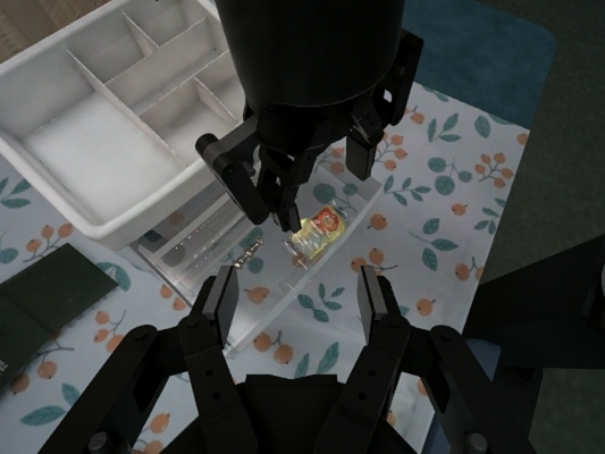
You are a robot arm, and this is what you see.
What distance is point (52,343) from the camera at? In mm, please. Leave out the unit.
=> 428
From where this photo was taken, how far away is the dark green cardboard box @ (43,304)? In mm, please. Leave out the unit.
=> 436
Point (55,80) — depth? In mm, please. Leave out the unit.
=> 297
